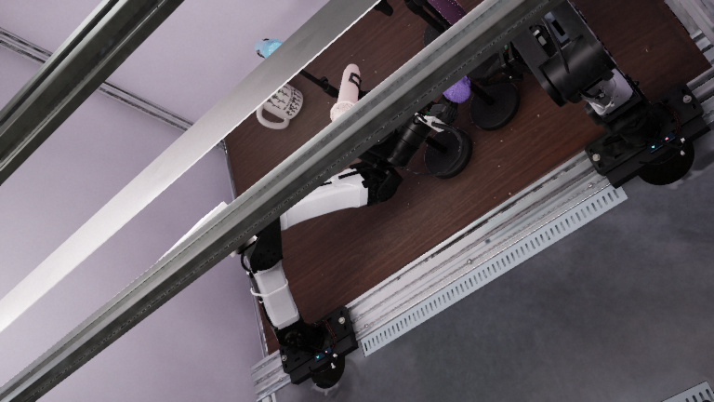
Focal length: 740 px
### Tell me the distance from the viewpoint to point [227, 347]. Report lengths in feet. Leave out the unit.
5.7

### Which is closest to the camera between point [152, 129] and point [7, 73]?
point [7, 73]

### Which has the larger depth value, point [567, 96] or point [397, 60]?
point [397, 60]

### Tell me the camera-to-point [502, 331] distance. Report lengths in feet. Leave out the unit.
4.5

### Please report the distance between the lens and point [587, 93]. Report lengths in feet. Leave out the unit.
3.3

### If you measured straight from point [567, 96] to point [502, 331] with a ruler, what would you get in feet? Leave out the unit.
1.7

